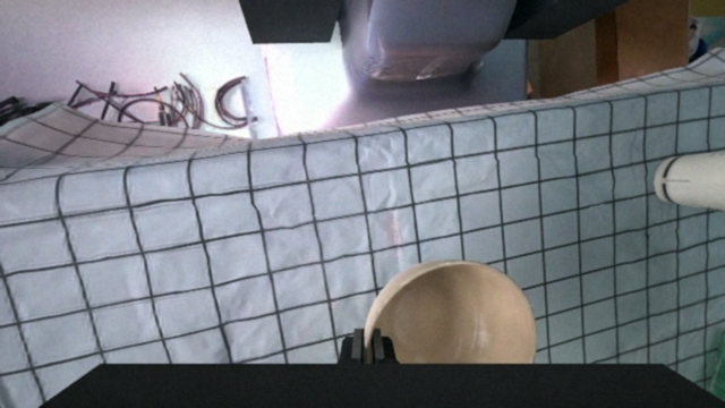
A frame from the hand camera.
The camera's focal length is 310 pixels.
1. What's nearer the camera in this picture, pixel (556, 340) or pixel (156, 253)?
Pixel (156, 253) is closer to the camera.
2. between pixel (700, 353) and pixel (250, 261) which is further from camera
That's pixel (700, 353).
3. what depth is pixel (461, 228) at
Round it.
I'd say 0.31m.
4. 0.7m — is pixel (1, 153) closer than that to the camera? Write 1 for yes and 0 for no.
1
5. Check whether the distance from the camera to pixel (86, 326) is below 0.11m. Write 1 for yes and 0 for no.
0
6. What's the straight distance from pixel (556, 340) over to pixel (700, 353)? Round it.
Around 0.23m.
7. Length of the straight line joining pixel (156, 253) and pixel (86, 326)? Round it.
It comes to 0.08m.
